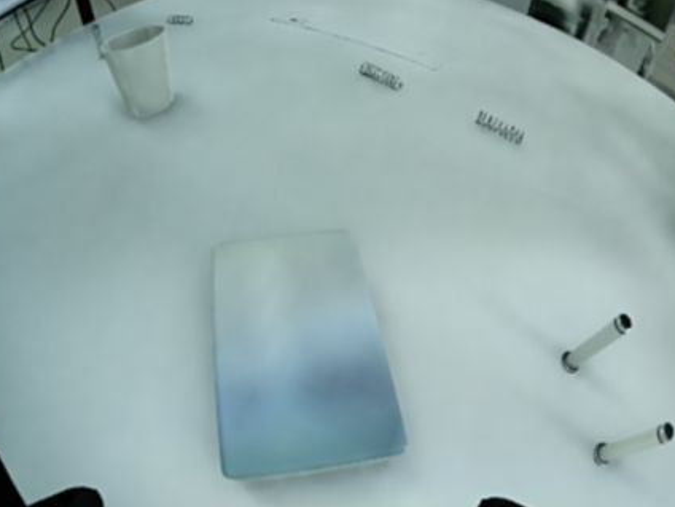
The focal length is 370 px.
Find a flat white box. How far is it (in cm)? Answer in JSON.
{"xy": [323, 408], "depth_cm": 15.2}
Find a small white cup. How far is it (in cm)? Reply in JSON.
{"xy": [150, 83], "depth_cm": 30.5}
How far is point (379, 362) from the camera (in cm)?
16.3
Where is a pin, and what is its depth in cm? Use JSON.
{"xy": [645, 439], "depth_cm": 12.4}
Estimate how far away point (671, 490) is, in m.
0.14
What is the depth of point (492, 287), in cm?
22.6
